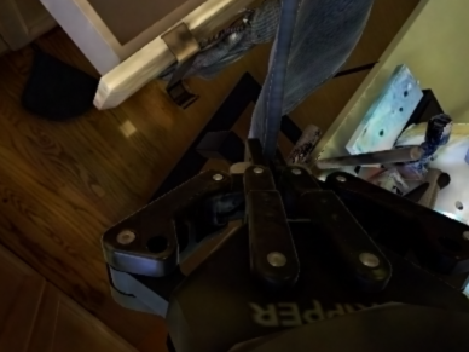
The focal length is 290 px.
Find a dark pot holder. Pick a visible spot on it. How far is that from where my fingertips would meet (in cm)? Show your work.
Where the fingertips would meet: pixel (258, 153), depth ≈ 17.3 cm
Dark pot holder: pixel (56, 94), depth ≈ 92.3 cm
Forward = object depth - fingertip depth = 92.3 - 17.3 = 75.0 cm
Right of the fingertips ≈ -55.2 cm
Down from the fingertips ≈ -26.2 cm
Total distance = √(forward² + right² + down²) = √(75.0² + (-55.2)² + (-26.2)²) = 96.7 cm
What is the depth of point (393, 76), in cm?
41.6
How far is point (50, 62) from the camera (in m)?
0.908
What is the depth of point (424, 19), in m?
0.476
